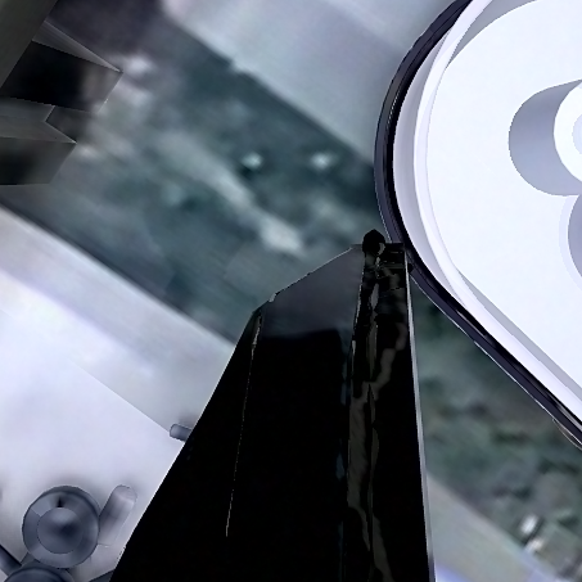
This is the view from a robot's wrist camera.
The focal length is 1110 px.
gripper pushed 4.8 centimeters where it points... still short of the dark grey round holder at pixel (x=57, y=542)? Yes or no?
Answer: Yes.
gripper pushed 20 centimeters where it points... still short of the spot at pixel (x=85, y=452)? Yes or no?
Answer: No.
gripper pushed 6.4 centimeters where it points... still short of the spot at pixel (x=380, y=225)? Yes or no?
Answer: Yes.
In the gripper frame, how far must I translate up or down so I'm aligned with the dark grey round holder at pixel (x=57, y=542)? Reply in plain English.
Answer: In the gripper's frame, the vertical correction needed to align with the dark grey round holder at pixel (x=57, y=542) is 14.5 centimeters down.
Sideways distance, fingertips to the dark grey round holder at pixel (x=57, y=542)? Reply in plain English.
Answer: Measured sideways from the fingers, the position of the dark grey round holder at pixel (x=57, y=542) is 8.7 centimeters to the left.
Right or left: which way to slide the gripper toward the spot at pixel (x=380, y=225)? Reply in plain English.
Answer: To grasp the spot at pixel (x=380, y=225), the jaws have to slide left.
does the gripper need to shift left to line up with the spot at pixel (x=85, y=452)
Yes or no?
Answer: Yes.
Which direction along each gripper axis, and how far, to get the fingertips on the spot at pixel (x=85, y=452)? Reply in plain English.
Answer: The fingertips will meet the spot at pixel (x=85, y=452) after a gripper-frame move of 8.2 centimeters to the left, 13.0 centimeters down and 10.7 centimeters forward.
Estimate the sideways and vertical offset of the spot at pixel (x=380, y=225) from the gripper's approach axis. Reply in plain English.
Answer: Aligning the claw with the spot at pixel (x=380, y=225) in gripper coordinates takes 1.3 centimeters to the left and 8.1 centimeters down.
